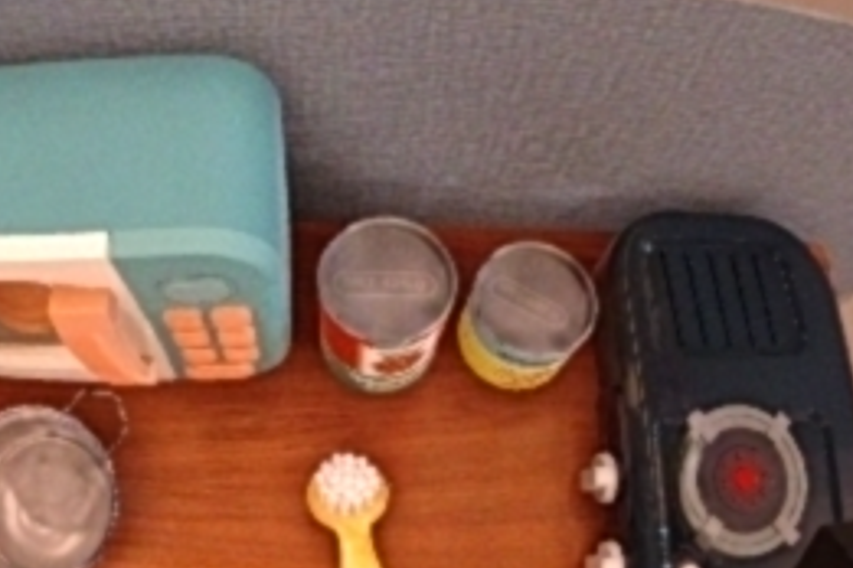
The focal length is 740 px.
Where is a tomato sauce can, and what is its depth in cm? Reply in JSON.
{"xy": [341, 350], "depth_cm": 36.8}
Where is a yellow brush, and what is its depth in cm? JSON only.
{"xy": [348, 488], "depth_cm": 35.8}
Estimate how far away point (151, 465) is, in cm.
38.3
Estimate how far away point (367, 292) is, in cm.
35.3
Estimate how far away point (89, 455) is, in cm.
37.9
